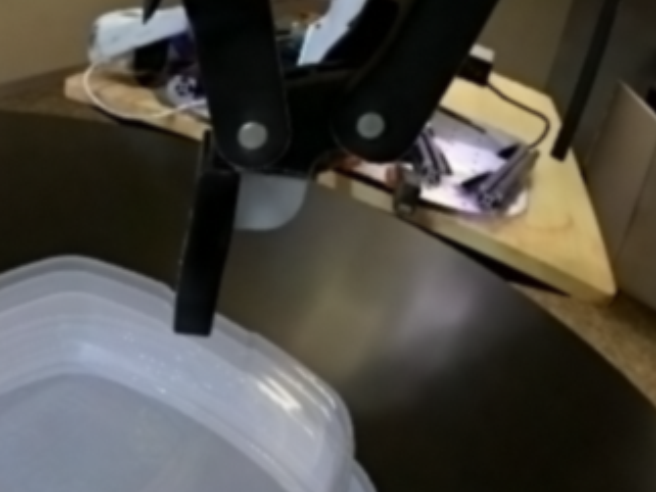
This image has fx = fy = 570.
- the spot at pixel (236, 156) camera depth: 0.087m
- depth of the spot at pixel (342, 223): 0.423m
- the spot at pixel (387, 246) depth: 0.412m
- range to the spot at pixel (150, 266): 0.313m
